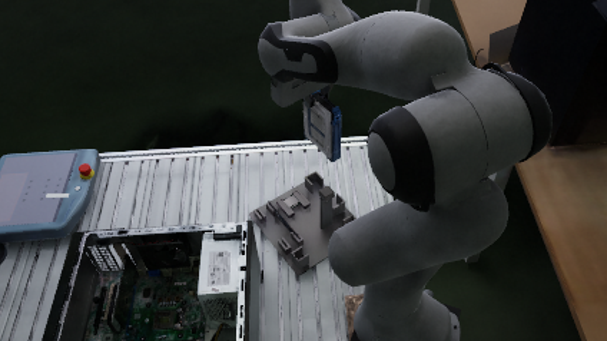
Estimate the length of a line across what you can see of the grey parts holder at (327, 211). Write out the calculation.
Actual size: about 20.3 cm
Opposite edges: (274, 246), (339, 194)
Apparent size = sqrt((339 - 274)^2 + (246 - 194)^2) = 83 px
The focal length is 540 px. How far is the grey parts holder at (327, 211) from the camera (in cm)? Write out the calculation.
Depth = focal length * actual size / apparent size = 540 * 20.3 / 83 = 132.1 cm
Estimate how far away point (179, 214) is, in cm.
135.2
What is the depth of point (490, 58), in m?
1.894
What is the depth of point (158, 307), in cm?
116.4
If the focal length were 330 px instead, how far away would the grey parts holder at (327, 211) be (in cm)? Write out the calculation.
Depth = focal length * actual size / apparent size = 330 * 20.3 / 83 = 80.7 cm
